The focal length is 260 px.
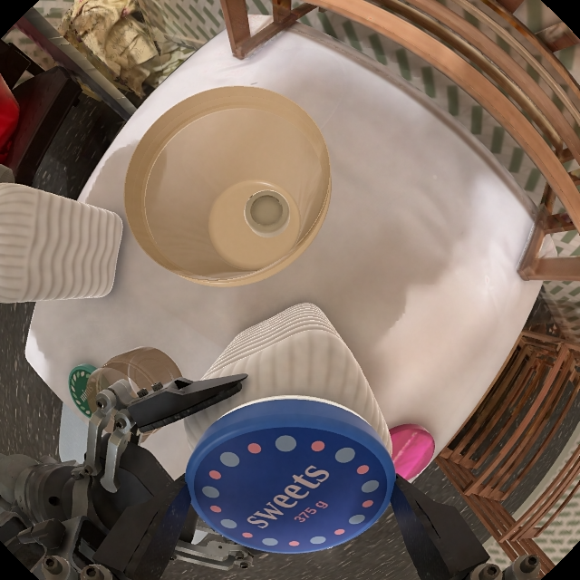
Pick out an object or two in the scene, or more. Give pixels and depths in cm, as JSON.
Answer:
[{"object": "blue jar lid", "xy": [257, 461], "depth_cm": 8.0}, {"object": "large beige container", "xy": [219, 148], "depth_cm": 20.2}, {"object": "dark brown chair", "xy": [57, 105], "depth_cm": 33.4}, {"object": "wooden shelf rack", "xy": [463, 72], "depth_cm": 13.1}]

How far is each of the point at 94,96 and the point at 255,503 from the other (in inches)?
52.25

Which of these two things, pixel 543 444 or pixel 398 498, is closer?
pixel 398 498

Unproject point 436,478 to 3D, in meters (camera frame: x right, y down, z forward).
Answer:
(0.606, 0.782, 0.777)

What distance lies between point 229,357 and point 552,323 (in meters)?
1.342

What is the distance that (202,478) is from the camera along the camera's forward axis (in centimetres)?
8.0

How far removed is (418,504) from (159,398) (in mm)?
111

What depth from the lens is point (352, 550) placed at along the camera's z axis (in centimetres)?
79.6

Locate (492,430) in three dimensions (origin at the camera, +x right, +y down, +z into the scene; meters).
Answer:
(0.854, 0.594, 0.769)

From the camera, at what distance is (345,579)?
812mm

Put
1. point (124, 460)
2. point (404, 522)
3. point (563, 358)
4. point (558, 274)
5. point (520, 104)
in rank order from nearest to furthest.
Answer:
point (404, 522), point (124, 460), point (558, 274), point (520, 104), point (563, 358)

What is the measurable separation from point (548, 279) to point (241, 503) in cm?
41.2

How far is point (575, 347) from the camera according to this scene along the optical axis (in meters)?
0.420

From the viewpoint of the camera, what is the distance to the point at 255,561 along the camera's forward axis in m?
0.800

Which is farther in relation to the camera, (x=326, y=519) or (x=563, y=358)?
(x=563, y=358)

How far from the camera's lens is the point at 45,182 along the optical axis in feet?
2.384

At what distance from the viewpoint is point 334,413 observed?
85mm

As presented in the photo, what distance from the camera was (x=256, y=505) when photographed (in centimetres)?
8.1
